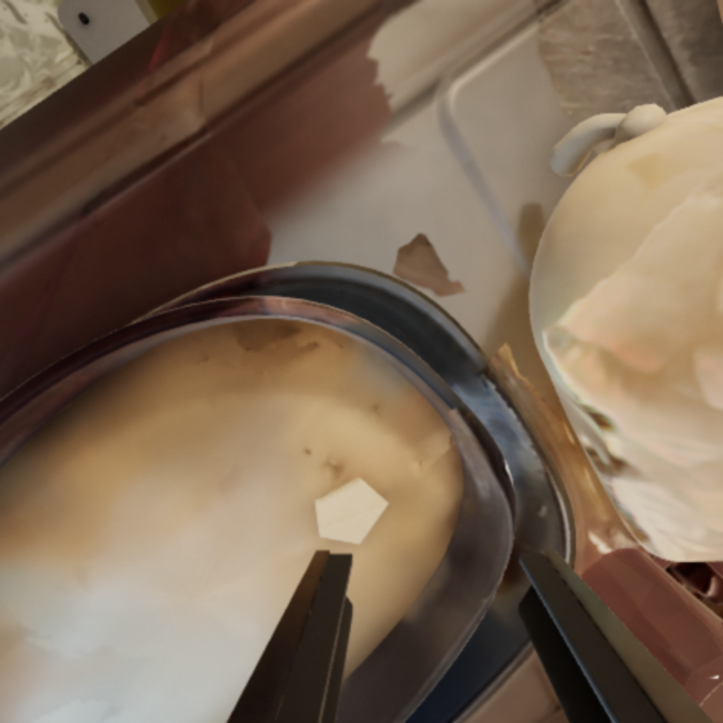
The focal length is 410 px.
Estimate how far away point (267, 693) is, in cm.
7.7
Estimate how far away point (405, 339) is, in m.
0.333
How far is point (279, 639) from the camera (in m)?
0.091
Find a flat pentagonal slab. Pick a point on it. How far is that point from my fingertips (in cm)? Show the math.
Where the fingertips would meet: at (434, 576), depth ≈ 13.6 cm
Flat pentagonal slab: at (345, 518), depth ≈ 22.4 cm
Forward = object depth - fingertip depth = 22.4 - 13.6 = 8.8 cm
Right of the fingertips ≈ -4.1 cm
Down from the fingertips ≈ 1.4 cm
Straight-line distance = √(forward² + right² + down²) = √(8.8² + (-4.1)² + 1.4²) = 9.8 cm
